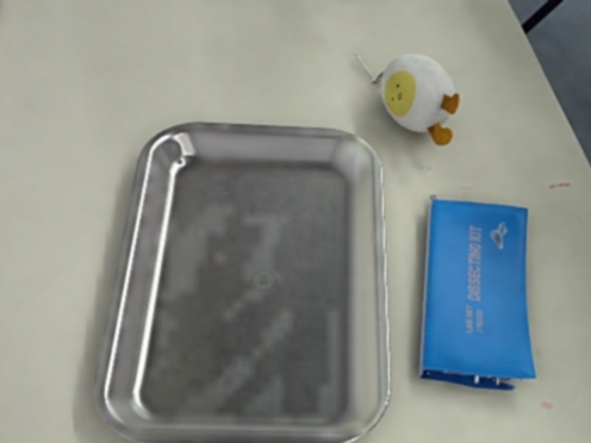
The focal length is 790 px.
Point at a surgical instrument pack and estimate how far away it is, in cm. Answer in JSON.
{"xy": [487, 260], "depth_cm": 66.0}
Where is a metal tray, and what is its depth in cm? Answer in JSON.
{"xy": [252, 329], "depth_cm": 61.8}
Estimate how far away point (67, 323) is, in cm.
61.0
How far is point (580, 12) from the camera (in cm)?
211.4
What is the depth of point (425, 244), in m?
0.681
